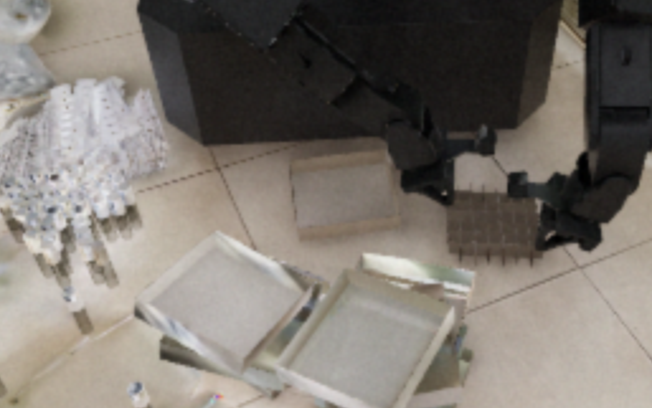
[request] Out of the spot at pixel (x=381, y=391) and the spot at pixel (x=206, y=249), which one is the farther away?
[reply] spot at pixel (x=206, y=249)
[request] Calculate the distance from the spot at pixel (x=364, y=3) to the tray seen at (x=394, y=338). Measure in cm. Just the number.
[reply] 49.0
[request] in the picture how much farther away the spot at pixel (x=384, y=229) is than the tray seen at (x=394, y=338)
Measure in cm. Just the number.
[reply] 26.7
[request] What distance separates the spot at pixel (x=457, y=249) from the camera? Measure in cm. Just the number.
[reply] 112.5
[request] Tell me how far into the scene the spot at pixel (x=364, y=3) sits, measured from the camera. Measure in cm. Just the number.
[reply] 113.3
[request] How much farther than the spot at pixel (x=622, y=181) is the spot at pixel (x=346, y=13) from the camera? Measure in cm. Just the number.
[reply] 18.4
